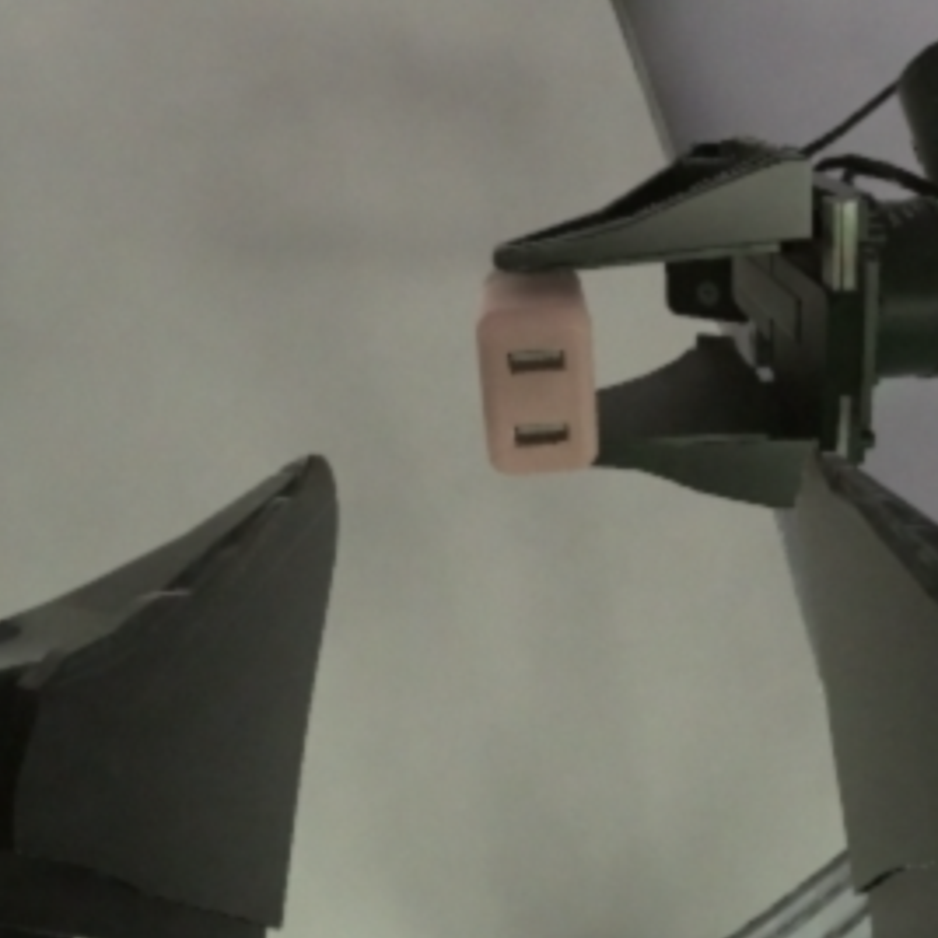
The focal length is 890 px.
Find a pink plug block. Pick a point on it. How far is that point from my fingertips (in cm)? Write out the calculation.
Where the fingertips would meet: pixel (558, 438), depth ≈ 13.6 cm
Pink plug block: pixel (519, 362), depth ≈ 20.6 cm
Ahead = object depth − fingertip depth = 20.6 − 13.6 = 7.0 cm
Right of the fingertips ≈ -1.0 cm
Down from the fingertips ≈ -1.2 cm
Straight-line distance = √(ahead² + right² + down²) = √(7.0² + (-1.0)² + (-1.2)²) = 7.2 cm
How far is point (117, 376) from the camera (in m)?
0.34
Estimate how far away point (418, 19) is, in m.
0.52
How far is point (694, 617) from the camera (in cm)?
49.9
